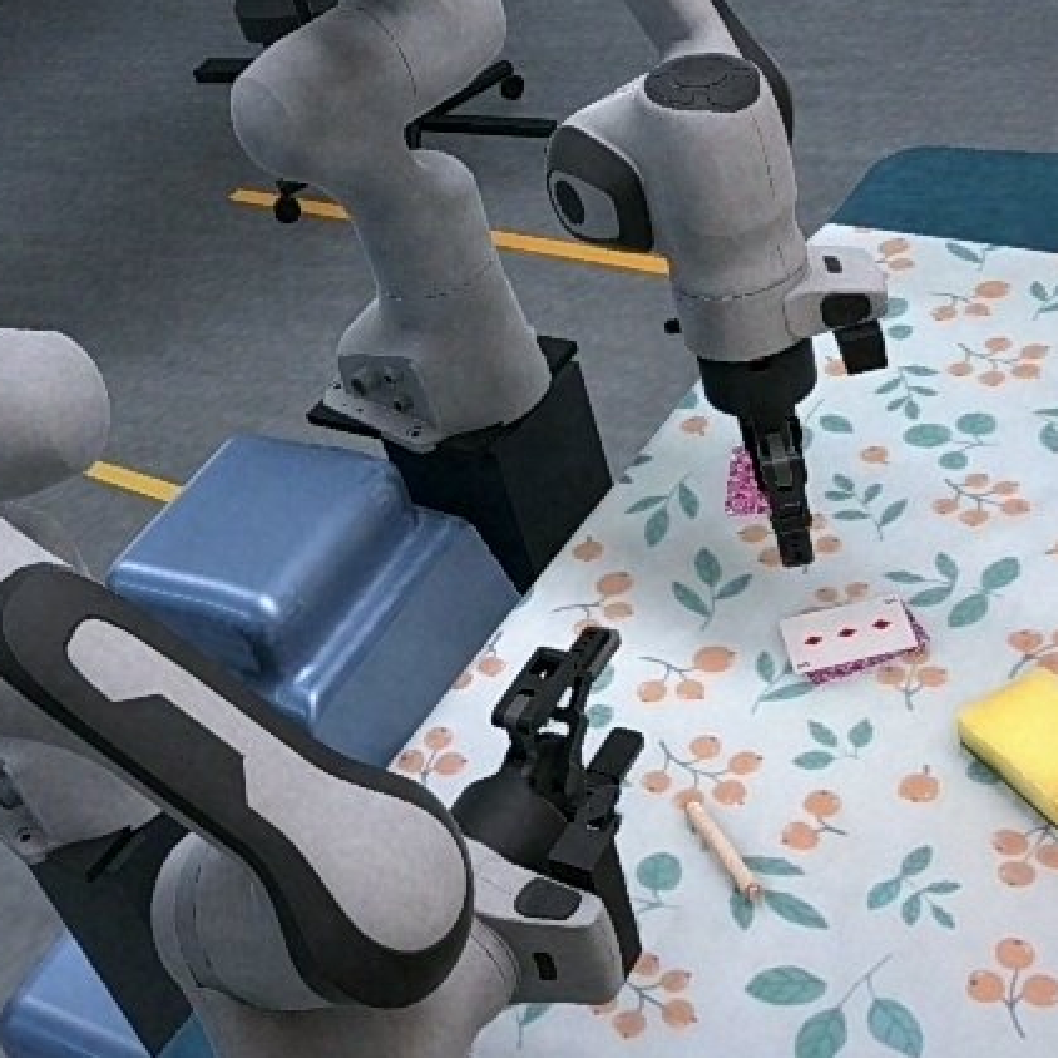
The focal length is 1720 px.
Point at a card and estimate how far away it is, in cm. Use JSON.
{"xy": [893, 630], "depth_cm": 121.5}
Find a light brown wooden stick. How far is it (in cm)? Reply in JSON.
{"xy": [695, 808], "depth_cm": 112.8}
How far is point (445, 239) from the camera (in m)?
1.447
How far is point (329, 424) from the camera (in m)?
1.624
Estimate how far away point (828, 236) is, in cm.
164.6
